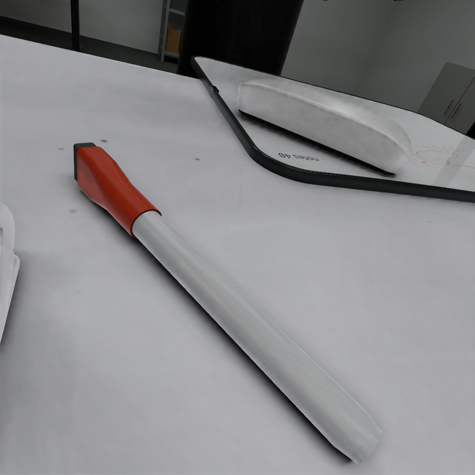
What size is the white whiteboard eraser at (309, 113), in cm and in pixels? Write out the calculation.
Real span: about 12.0 cm
Opposite edges: (239, 85), (412, 156)
Apparent span = sqrt((412 - 239)^2 + (156 - 85)^2) = 187 px
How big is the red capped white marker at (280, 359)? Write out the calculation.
Real span: about 8.0 cm
Opposite edges: (138, 217), (372, 451)
Apparent span = sqrt((372 - 138)^2 + (451 - 217)^2) = 331 px
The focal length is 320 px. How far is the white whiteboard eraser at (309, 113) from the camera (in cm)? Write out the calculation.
Depth = focal length * real span / apparent span = 320 * 12.0 / 187 = 20.5 cm
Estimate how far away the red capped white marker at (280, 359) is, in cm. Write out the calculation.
Depth = focal length * real span / apparent span = 320 * 8.0 / 331 = 7.7 cm
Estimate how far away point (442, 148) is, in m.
0.327
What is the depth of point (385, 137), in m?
0.189
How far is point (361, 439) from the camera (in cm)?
6.2
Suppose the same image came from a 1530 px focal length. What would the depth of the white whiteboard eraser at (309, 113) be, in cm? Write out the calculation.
Depth = focal length * real span / apparent span = 1530 * 12.0 / 187 = 98.2 cm
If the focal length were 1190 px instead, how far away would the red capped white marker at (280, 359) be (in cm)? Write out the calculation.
Depth = focal length * real span / apparent span = 1190 * 8.0 / 331 = 28.8 cm
